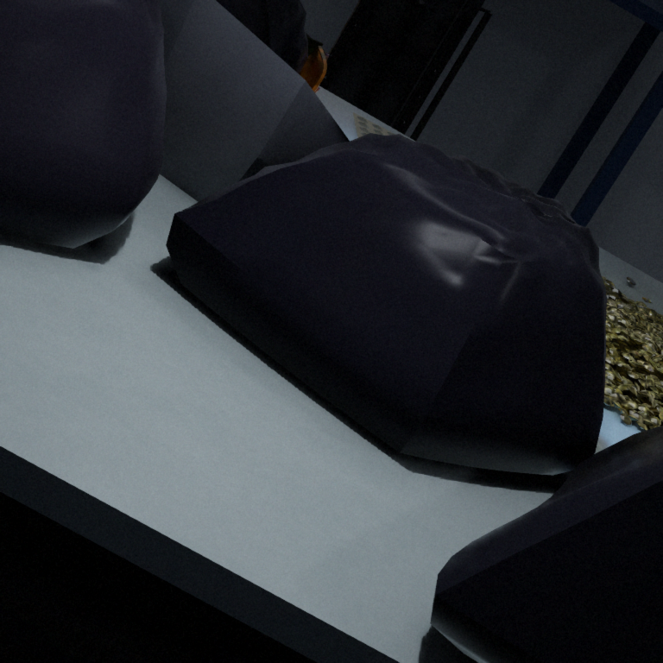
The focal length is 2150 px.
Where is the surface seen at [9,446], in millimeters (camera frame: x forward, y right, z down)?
(1219, -182, 65)

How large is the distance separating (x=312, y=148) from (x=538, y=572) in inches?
23.22

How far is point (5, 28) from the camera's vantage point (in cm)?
142.8

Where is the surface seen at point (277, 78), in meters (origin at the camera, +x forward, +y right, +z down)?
(1.705, -0.043, -0.201)

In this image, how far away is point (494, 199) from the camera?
160.2cm

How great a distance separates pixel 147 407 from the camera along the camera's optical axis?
136.8 cm

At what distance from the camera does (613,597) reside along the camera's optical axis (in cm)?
125.1

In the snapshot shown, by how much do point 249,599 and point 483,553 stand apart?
0.145m

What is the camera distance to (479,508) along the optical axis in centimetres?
152.5

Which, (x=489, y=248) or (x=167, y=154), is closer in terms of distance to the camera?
(x=489, y=248)

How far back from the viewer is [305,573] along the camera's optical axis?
4.200ft

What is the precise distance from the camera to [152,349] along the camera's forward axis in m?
1.458

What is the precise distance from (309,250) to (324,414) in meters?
0.117

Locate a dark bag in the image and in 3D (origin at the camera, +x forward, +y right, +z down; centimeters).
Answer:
[483,377], at (152.3, 10.8, 3.3)

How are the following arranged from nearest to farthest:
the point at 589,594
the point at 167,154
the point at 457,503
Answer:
the point at 589,594 < the point at 457,503 < the point at 167,154

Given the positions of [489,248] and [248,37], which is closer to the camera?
[489,248]

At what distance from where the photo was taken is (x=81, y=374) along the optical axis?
1.360 m

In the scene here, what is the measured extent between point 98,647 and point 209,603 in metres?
1.437
